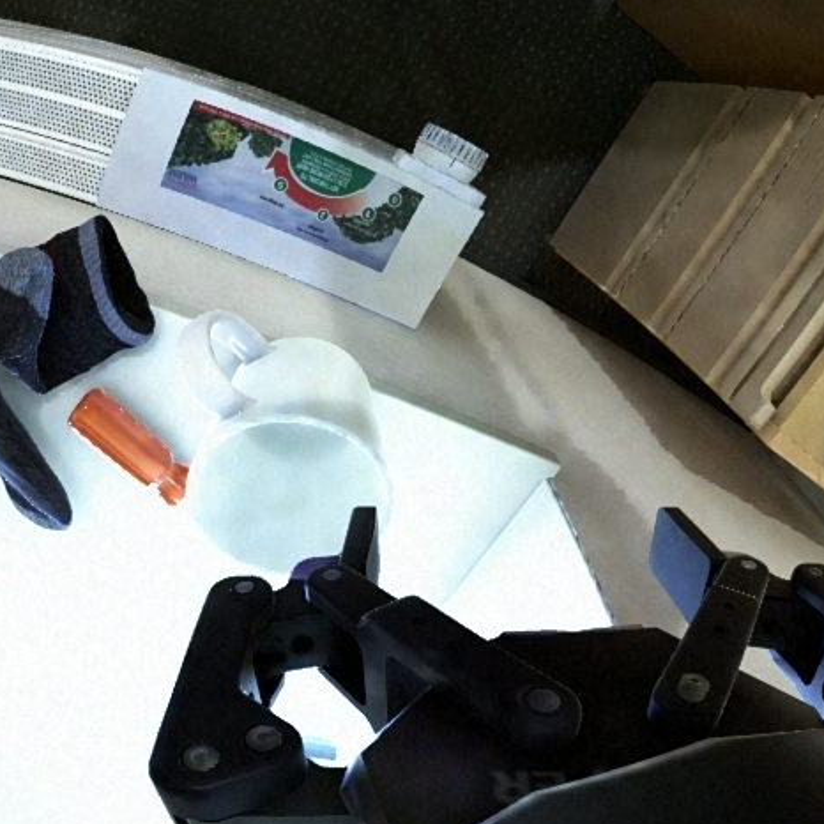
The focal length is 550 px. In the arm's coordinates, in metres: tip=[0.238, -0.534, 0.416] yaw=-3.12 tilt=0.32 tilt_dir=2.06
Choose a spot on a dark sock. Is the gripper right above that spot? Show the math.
Dark sock: pixel (52, 310)
Going straight down, the gripper lands at: (406, 255)
Offset right in the image ≈ -0.214 m
Offset up in the image ≈ 0.040 m (measured in the arm's xy plane; from this camera angle, the point appears below the landing spot)
Image right, in the arm's axes = (cos(yaw), sin(yaw)) = (cos(-3.12), sin(-3.12)) = (-1.000, -0.022)
Image up, in the arm's axes = (-sin(yaw), cos(yaw)) = (0.022, -1.000)
Move = offset right * image right + offset up * image up = -0.214 * (-1.000, -0.022) + 0.040 * (0.022, -1.000) = (0.215, -0.035) m
New position = tip + move = (0.238, -0.534) + (0.215, -0.035) = (0.453, -0.569) m
Distance to move = sqrt(0.215^2 + (-0.035)^2) = 0.218 m
Lined up (within 0.02 m)? 0.218 >= 0.02, so no
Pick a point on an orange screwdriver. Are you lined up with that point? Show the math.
Orange screwdriver: pixel (121, 448)
Going straight down, the gripper lands at: (406, 255)
Offset right in the image ≈ -0.188 m
Offset up in the image ≈ -0.045 m
Image right, in the arm's axes = (cos(yaw), sin(yaw)) = (cos(-3.12), sin(-3.12)) = (-1.000, -0.022)
Image up, in the arm's axes = (-sin(yaw), cos(yaw)) = (0.022, -1.000)
Move = offset right * image right + offset up * image up = -0.188 * (-1.000, -0.022) + (-0.045) * (0.022, -1.000) = (0.187, 0.049) m
New position = tip + move = (0.238, -0.534) + (0.187, 0.049) = (0.425, -0.485) m
Distance to move = sqrt(0.187^2 + 0.049^2) = 0.193 m
Lined up (within 0.02 m)? 0.193 >= 0.02, so no
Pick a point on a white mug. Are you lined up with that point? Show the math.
White mug: pixel (287, 407)
Going straight down, the gripper lands at: (406, 255)
Offset right in the image ≈ -0.075 m
Offset up in the image ≈ 0.010 m (measured in the arm's xy plane; from this camera angle, the point appears below the landing spot)
Image right, in the arm's axes = (cos(yaw), sin(yaw)) = (cos(-3.12), sin(-3.12)) = (-1.000, -0.022)
Image up, in the arm's axes = (-sin(yaw), cos(yaw)) = (0.022, -1.000)
Move = offset right * image right + offset up * image up = -0.075 * (-1.000, -0.022) + 0.010 * (0.022, -1.000) = (0.075, -0.008) m
New position = tip + move = (0.238, -0.534) + (0.075, -0.008) = (0.313, -0.542) m
Distance to move = sqrt(0.075^2 + (-0.008)^2) = 0.075 m
Lined up (within 0.02 m)? 0.075 >= 0.02, so no
